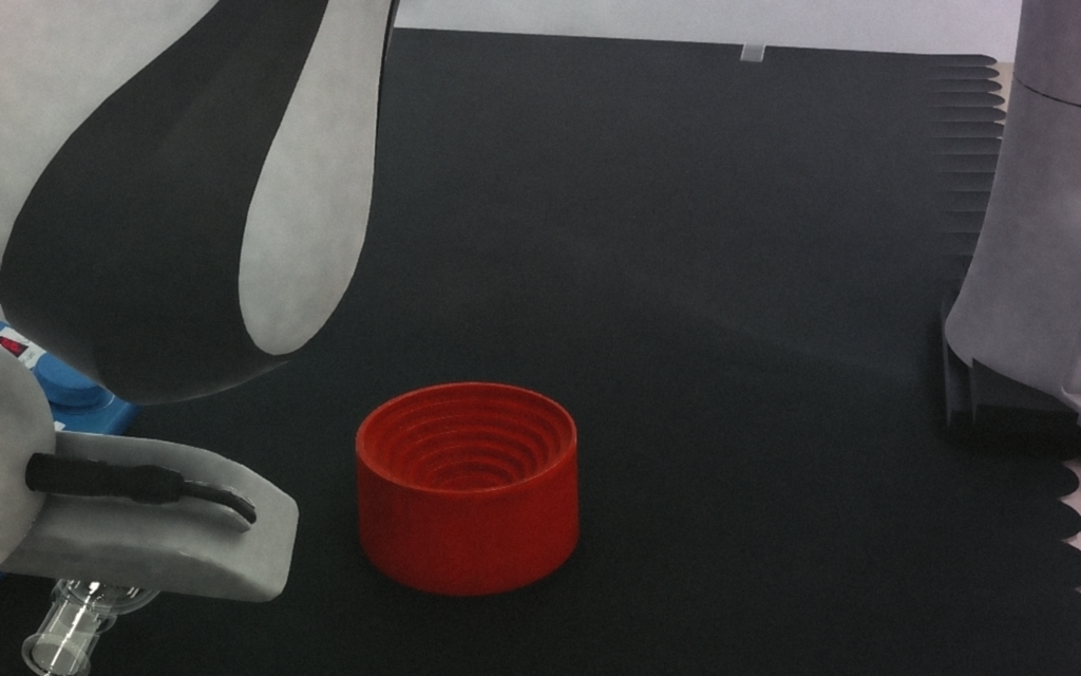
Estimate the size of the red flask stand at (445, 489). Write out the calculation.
Physical size ≈ 9.3 cm
Edge pixels: (358, 492), (577, 485)
Apparent size = sqrt((577 - 358)^2 + (492 - 485)^2) = 219 px
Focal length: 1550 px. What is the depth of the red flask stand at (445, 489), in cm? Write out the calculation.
Distance from the camera = focal length * physical size / apparent size = 1550 * 9.3 / 219 = 65.8 cm
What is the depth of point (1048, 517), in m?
0.693
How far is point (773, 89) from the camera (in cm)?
125.5
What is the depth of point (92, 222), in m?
0.337
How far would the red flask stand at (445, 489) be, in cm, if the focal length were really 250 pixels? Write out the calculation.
Distance from the camera = focal length * physical size / apparent size = 250 * 9.3 / 219 = 10.6 cm
